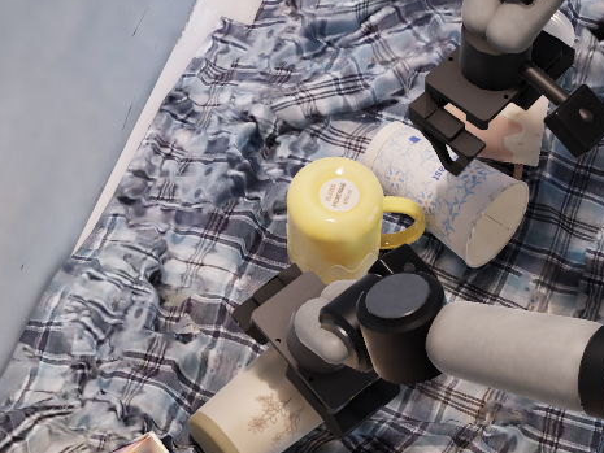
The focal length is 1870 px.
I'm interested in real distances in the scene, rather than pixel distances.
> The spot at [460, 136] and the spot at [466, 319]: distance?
26 cm
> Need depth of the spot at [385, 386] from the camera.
149 cm
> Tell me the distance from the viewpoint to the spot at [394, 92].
178 cm
